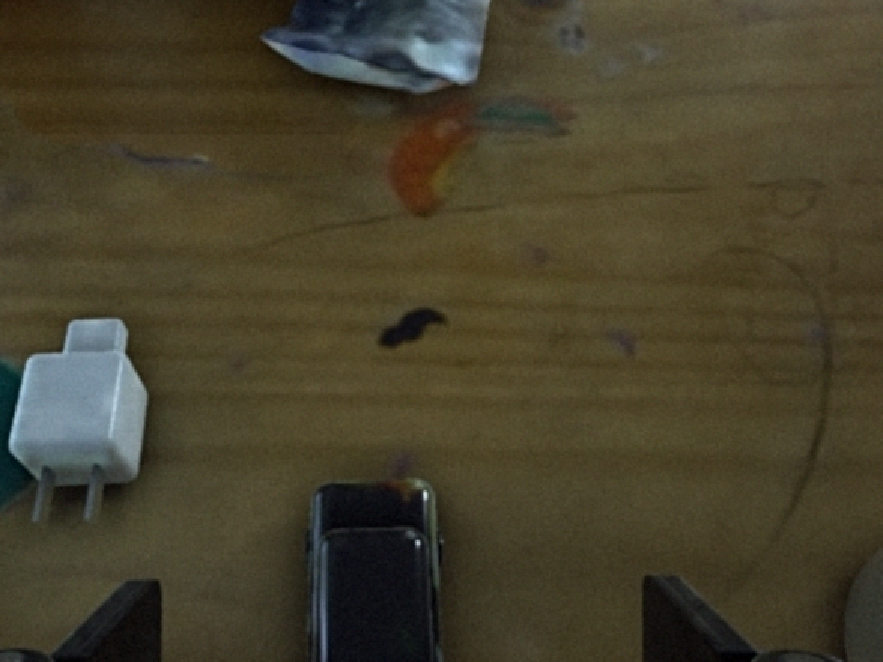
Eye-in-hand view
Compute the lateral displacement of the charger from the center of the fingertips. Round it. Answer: It's 3 inches left.
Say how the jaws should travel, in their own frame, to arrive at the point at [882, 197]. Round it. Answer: Move 6 inches right, 4 inches up and 5 inches forward.
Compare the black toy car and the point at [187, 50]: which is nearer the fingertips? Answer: It would be the black toy car.
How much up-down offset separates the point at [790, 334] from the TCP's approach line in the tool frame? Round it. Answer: Just 2 inches up.
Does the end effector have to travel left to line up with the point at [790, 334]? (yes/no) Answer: No.
